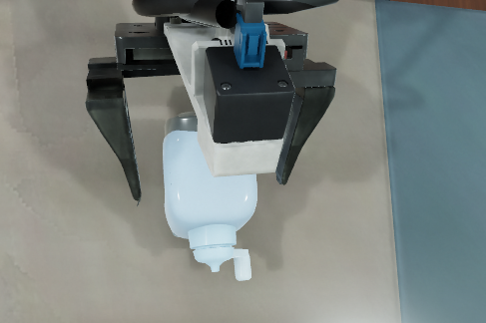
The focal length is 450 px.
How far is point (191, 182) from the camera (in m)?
0.263
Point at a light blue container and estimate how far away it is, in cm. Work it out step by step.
Position in the image: (214, 214)
Opposite edges: (164, 196), (257, 196)
Span in pixels = 257 - 164 = 93 px
Real span: about 5.5 cm
Distance = focal length * real span / span in pixels = 450 * 5.5 / 93 = 26.6 cm
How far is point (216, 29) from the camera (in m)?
0.213
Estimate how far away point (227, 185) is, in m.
0.267
